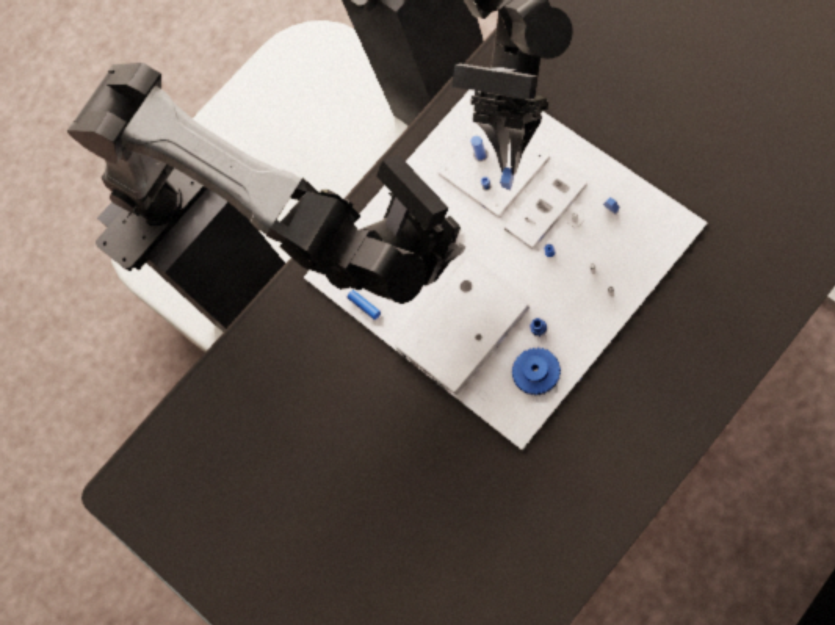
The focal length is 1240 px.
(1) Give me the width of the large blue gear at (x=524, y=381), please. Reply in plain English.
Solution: Measured across, the large blue gear at (x=524, y=381) comes to 0.06 meters.
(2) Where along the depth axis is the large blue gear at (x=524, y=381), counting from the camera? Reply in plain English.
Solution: Looking through the camera, the large blue gear at (x=524, y=381) is about 1.57 meters away.
